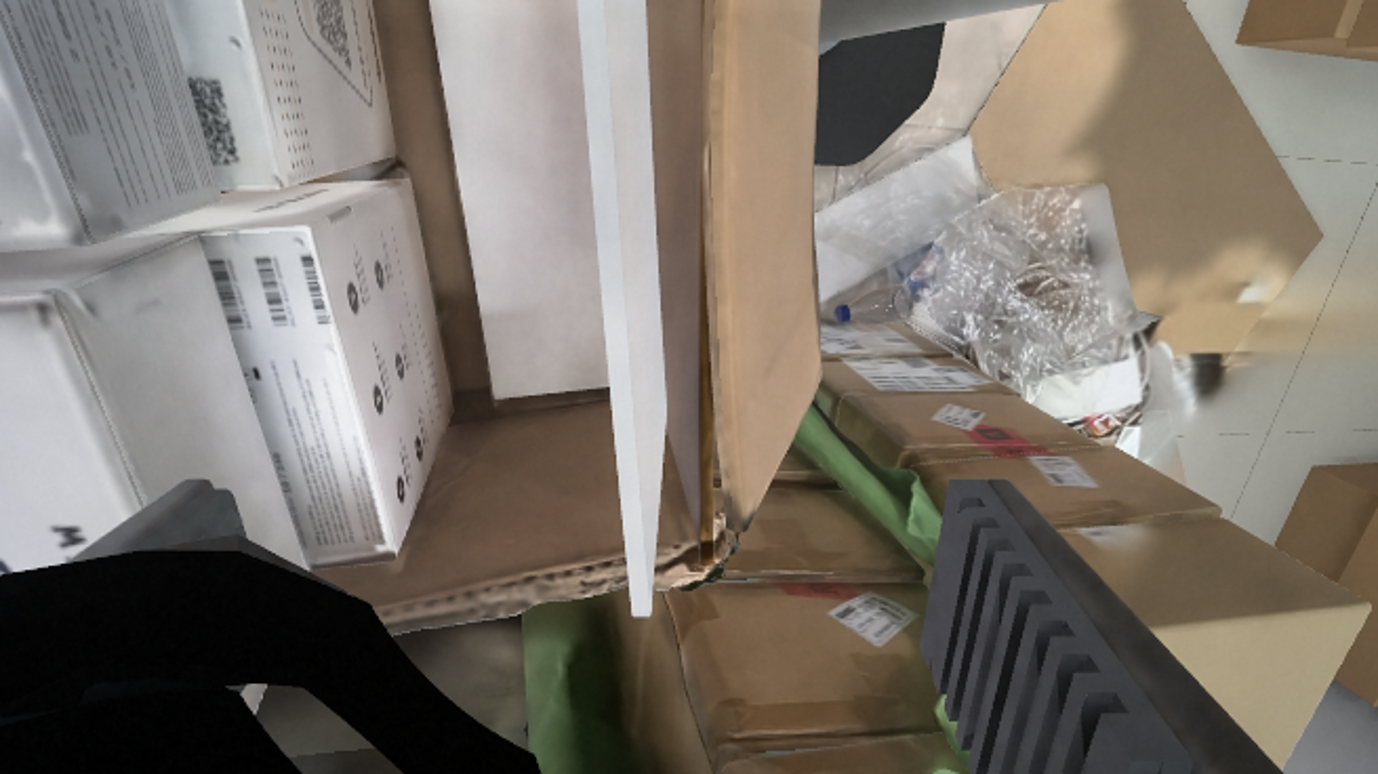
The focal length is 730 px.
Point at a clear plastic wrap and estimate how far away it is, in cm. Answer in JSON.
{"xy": [973, 293], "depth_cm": 125.1}
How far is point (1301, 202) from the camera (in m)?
1.492
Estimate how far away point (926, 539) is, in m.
0.720
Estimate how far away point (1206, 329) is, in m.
1.575
